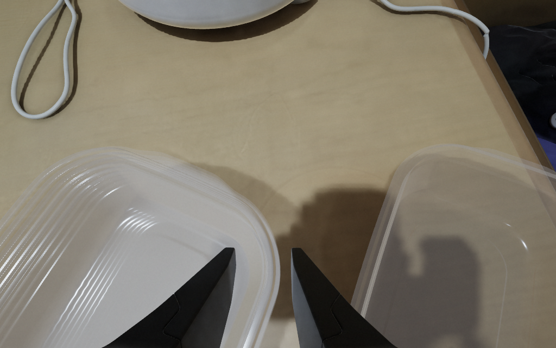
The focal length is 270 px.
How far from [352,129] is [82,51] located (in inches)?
11.98

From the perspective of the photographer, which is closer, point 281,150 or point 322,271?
point 322,271

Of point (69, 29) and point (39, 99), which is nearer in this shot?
point (39, 99)

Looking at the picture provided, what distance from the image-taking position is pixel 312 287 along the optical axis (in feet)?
0.274

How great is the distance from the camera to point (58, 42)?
12.04 inches

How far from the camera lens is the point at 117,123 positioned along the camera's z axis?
10.50 inches

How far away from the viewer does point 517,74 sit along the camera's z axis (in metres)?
0.491

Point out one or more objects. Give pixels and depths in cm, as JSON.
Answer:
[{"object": "rice cooker power cord", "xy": [65, 54], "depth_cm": 28.4}]

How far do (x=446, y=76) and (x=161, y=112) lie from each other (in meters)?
0.288

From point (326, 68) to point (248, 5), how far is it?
0.096 meters

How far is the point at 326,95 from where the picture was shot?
270mm

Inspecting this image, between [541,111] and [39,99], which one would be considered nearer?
[39,99]

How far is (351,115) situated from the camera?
10.29 inches

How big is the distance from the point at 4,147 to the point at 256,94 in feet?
0.815

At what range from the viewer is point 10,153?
0.850ft

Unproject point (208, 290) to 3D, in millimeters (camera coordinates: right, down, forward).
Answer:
(-21, 35, 82)

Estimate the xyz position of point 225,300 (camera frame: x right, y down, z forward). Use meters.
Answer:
(-0.019, 0.045, 0.096)

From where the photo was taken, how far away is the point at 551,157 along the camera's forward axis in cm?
40.0
